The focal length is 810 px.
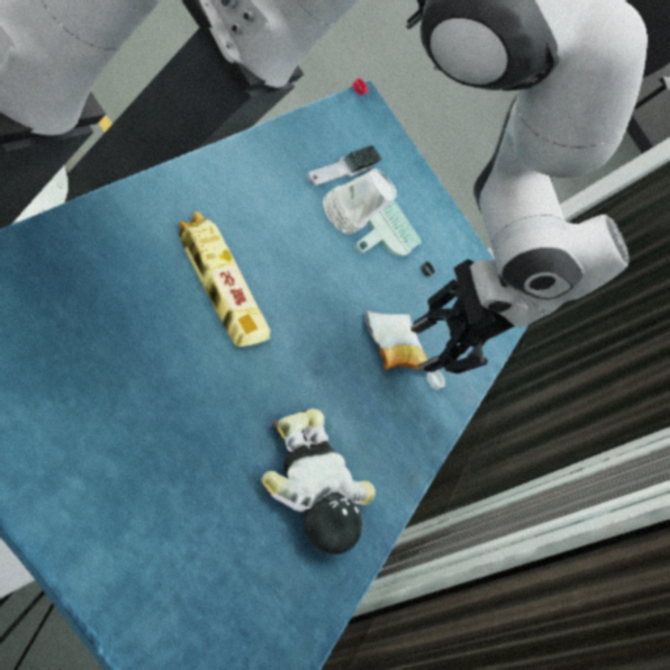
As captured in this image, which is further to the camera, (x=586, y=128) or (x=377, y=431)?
(x=377, y=431)

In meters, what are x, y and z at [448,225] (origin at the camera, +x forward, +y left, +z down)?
(1.618, -0.225, -0.217)

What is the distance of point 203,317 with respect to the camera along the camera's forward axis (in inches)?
40.44

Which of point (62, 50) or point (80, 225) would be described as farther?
point (80, 225)

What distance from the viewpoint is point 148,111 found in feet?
4.716

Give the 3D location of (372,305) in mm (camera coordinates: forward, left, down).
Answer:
(1306, -60, -47)

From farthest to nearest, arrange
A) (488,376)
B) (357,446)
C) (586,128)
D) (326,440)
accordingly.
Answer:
(488,376) > (357,446) > (326,440) > (586,128)

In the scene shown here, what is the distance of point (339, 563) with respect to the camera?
39.66 inches

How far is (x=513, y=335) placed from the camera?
1.610m

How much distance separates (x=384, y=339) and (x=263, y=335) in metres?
0.251

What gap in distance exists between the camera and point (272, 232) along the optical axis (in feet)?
3.955

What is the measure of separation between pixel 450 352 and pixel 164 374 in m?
0.441

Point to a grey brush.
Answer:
[352, 168]

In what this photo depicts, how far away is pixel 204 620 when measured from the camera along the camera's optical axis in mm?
838

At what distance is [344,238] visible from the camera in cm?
133.4

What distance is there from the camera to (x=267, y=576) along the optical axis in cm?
92.0

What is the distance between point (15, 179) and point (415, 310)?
0.671m

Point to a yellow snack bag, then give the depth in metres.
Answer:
[221,295], 1.041 metres

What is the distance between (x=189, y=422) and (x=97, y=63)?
412 mm
